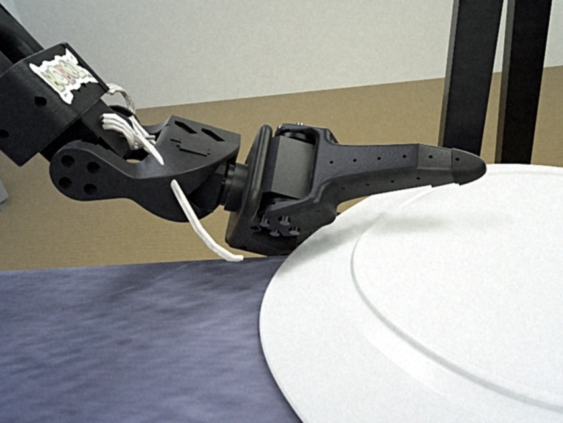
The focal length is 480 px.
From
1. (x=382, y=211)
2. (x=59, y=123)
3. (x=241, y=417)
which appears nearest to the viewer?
(x=241, y=417)

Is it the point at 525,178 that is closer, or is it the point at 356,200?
the point at 525,178

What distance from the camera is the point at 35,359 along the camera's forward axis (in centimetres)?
19.4

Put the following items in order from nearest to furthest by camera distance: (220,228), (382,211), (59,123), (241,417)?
(241,417) → (59,123) → (382,211) → (220,228)

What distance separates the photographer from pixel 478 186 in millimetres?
216

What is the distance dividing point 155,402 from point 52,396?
4.1 cm

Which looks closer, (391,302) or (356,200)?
(391,302)

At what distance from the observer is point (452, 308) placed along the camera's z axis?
0.15 m

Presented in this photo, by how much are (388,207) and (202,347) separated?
0.318 feet

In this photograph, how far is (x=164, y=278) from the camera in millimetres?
229

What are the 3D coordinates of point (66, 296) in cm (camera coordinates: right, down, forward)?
(-10.2, 4.0, 23.0)

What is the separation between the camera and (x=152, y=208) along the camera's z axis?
0.20 m

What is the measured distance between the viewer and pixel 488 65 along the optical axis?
11.66 inches

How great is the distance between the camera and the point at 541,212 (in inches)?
7.45

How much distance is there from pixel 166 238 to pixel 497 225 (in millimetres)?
1717

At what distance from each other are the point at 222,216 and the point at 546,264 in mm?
1766

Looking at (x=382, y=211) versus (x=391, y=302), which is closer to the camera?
(x=391, y=302)

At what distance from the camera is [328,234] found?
8.62 inches

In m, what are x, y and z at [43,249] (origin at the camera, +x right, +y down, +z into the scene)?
(-0.941, 0.150, 1.920)

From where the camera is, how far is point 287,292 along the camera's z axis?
19.0 cm

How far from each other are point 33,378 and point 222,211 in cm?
175.8

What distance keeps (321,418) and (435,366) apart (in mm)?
36

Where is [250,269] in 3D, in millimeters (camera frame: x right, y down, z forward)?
(-14, 27, 223)
